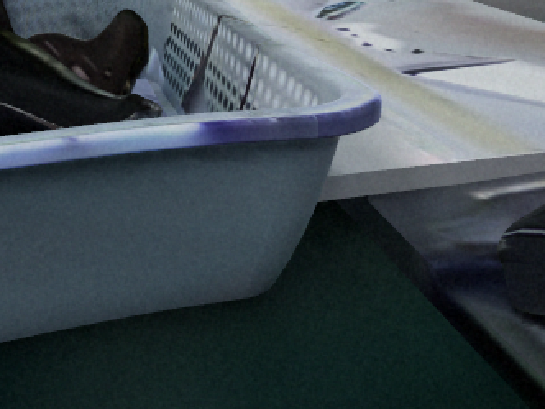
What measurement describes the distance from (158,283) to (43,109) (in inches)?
5.15

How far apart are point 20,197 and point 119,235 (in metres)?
0.044

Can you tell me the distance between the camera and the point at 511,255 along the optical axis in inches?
11.66

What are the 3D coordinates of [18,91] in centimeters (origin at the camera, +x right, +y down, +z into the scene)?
(-14.4, -6.4, 31.7)

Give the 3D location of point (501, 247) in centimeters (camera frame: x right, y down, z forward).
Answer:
(11.1, 2.0, 30.4)

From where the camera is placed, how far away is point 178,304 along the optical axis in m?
0.282

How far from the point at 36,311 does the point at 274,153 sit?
12.4cm

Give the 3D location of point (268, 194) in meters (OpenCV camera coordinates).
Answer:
(-0.002, -0.004, 0.247)

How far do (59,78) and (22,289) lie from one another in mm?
163

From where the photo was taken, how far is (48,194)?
21.4 cm

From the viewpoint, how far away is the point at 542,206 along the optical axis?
334mm

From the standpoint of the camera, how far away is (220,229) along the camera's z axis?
0.254 metres

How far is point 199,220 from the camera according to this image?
0.247m

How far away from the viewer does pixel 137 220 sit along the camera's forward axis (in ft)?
0.780

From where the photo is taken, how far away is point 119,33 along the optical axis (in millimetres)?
440

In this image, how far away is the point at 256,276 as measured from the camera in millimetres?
282

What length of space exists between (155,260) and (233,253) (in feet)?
0.115
